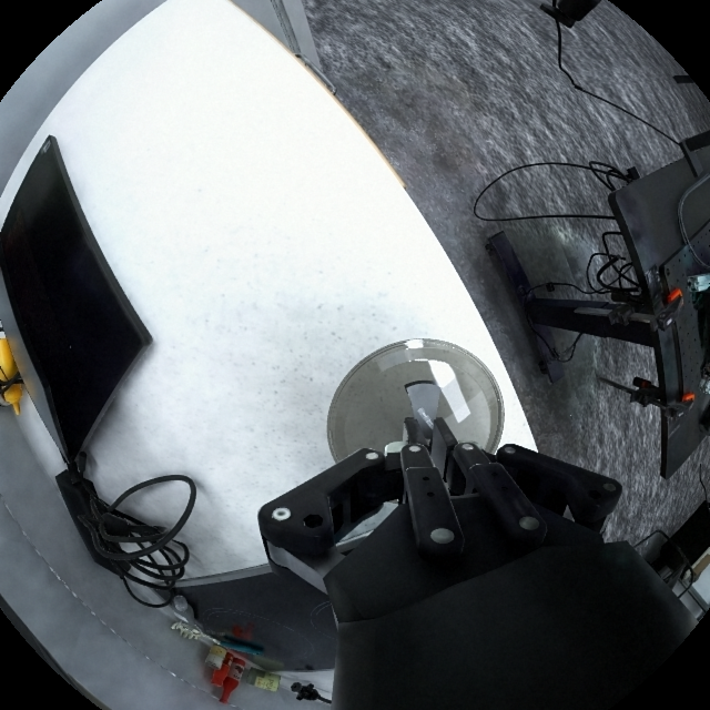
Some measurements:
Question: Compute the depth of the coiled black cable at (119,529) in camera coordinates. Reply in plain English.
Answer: Close to 8 in.

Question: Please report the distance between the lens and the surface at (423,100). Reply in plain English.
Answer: Somewhere near 35 in.

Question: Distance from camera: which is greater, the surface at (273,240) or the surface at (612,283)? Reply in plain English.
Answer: Farther: the surface at (612,283)

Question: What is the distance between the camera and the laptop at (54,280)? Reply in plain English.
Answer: Looks like 8 in.

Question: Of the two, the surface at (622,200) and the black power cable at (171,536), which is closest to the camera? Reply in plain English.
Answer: The nearer one is the black power cable at (171,536).

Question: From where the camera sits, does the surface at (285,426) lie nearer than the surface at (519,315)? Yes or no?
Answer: yes

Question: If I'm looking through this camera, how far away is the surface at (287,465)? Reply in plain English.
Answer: Around 9 in.

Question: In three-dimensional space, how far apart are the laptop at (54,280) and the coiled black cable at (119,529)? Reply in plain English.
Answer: Around 11 in.

